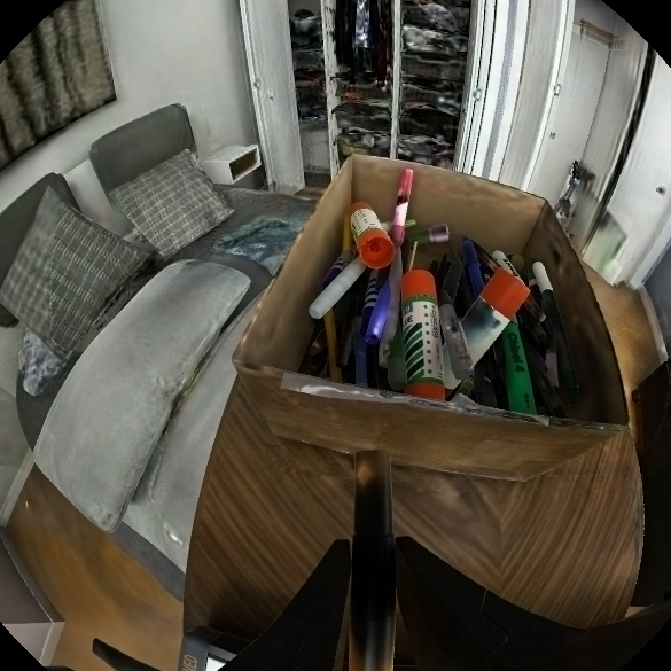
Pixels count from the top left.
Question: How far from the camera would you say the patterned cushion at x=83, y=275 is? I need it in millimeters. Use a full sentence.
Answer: The estimated depth of the patterned cushion at x=83, y=275 from the camera is 732 mm.

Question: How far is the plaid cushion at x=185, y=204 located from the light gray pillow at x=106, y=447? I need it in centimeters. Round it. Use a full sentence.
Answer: distance from the plaid cushion at x=185, y=204 to the light gray pillow at x=106, y=447 is roughly 107 cm

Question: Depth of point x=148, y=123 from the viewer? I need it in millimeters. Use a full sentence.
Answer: Seen from the camera, point x=148, y=123 lies at a depth of 1015 mm.

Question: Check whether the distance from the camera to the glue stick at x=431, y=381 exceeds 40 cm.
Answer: Nope.

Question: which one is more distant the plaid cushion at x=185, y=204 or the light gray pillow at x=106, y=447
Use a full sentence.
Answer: Between the light gray pillow at x=106, y=447 and the plaid cushion at x=185, y=204, the one that lies farther from the camera is the plaid cushion.

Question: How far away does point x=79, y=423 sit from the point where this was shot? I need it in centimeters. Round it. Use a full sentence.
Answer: From where the picture was taken, point x=79, y=423 is about 40 cm away.

